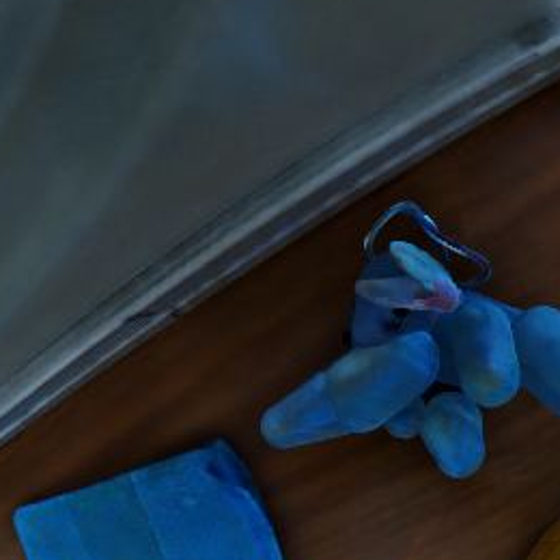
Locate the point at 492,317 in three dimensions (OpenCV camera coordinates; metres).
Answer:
(0.054, 0.007, 0.135)

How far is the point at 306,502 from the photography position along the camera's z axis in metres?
0.180

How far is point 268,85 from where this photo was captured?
0.102m

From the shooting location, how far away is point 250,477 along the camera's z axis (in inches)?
7.13

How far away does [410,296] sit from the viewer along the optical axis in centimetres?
13.5

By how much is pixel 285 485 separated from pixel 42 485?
0.104 metres

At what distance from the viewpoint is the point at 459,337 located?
0.137 m

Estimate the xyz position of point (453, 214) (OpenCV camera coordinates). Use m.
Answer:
(0.058, -0.024, 0.179)

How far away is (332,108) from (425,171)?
6.5 centimetres

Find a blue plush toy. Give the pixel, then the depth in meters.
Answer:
(535, 345), 0.130 meters

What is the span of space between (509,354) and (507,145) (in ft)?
0.272

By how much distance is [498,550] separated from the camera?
0.165m

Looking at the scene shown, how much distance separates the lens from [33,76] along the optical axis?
0.096m

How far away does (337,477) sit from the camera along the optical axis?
0.179 m

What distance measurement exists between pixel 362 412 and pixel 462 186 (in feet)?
0.287
